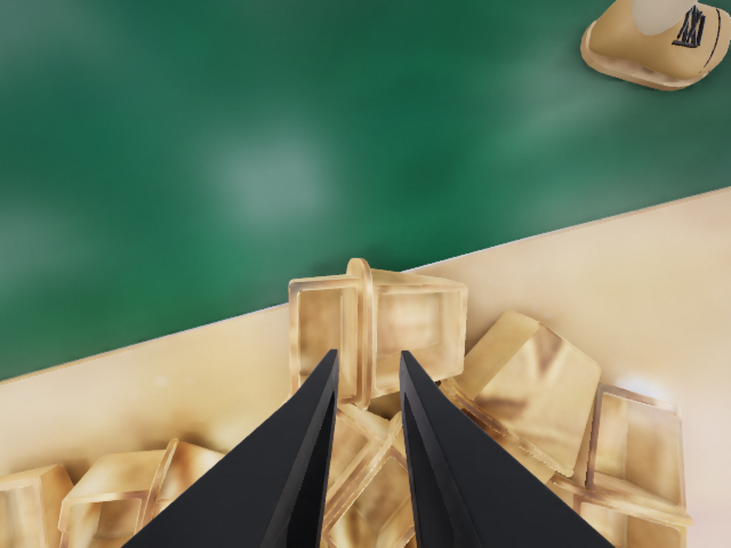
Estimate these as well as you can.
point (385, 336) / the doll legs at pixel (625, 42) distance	8 inches
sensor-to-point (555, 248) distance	6 inches
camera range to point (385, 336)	6 inches
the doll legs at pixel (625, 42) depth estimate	5 inches
